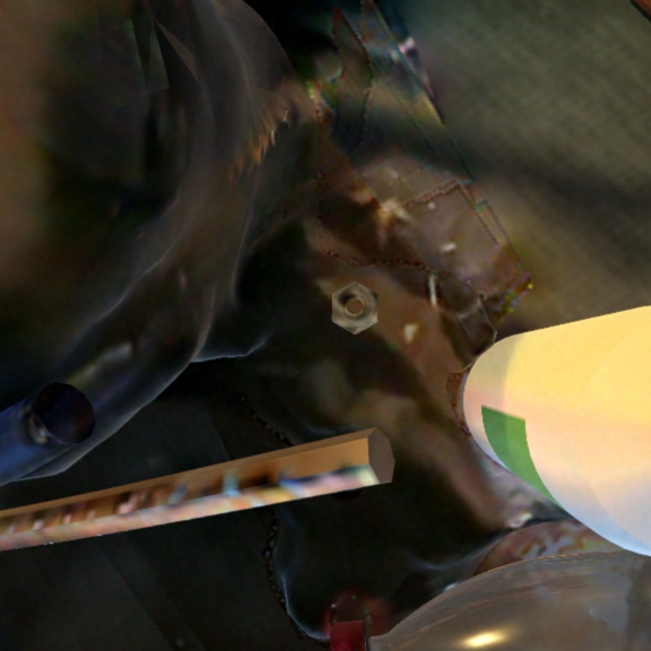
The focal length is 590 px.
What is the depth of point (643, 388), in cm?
12.8
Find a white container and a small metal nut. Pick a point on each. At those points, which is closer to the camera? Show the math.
White container: at (588, 415), depth ≈ 13.1 cm
Small metal nut: at (355, 323), depth ≈ 25.5 cm
Compare the depths: 13.1 < 25.5
Closer: white container
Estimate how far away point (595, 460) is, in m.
0.13
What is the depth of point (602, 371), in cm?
13.2
